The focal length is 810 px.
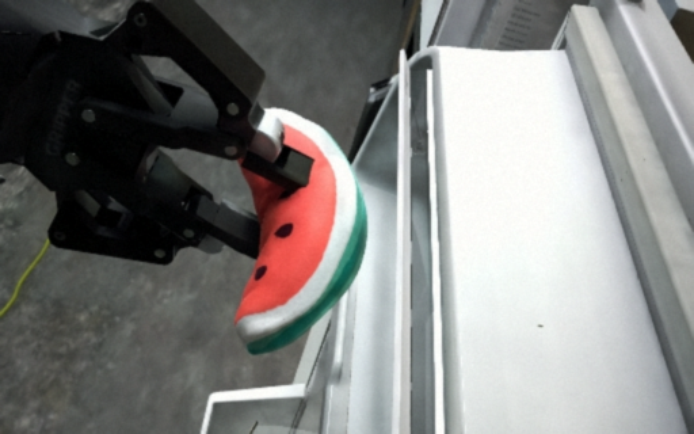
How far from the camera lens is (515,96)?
0.471 m

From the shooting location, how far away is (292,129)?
38.0 cm

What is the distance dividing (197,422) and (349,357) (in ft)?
6.101

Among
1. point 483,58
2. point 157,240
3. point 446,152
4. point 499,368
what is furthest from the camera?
point 483,58

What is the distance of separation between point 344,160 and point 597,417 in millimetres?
150

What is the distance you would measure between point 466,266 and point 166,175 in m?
0.139

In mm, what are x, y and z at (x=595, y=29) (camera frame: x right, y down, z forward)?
(149, -112, 488)

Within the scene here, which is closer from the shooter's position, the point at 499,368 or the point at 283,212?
the point at 499,368

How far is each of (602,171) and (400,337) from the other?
0.523 feet

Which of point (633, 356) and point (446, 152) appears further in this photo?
point (446, 152)

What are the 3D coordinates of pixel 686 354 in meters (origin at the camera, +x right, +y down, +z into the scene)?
(0.123, 0.050, 0.294)

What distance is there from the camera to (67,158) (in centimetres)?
34.0

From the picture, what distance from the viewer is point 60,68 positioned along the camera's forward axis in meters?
0.323

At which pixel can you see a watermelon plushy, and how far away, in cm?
[271,312], 31.1 cm

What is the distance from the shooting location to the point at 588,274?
0.352 metres

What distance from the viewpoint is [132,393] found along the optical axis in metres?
2.217

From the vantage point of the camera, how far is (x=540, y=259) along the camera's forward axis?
1.181 ft

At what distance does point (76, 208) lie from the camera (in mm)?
366
